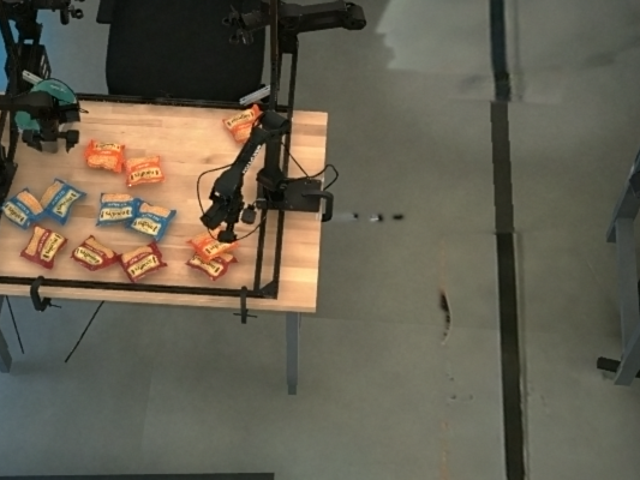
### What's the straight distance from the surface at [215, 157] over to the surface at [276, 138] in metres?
0.49

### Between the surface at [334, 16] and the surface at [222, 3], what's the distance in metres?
0.68

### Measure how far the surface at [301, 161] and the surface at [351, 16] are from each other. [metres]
0.54

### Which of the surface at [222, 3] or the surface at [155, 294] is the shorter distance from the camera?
surface at [155, 294]

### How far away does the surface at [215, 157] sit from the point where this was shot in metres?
4.14

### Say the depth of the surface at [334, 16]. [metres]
4.23

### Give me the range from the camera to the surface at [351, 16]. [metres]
4.22

